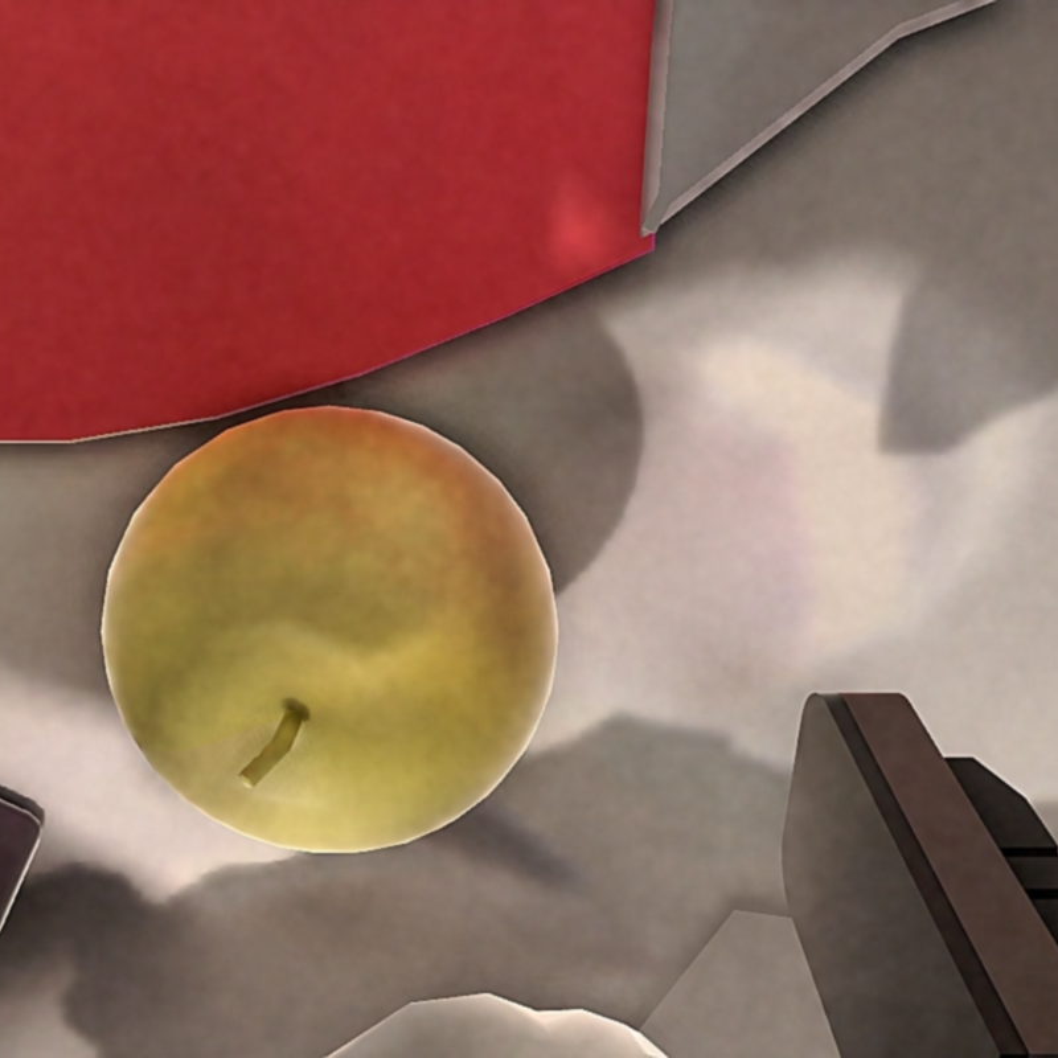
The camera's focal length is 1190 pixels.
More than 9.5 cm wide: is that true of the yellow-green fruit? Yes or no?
No.
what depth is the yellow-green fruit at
11.0 cm.
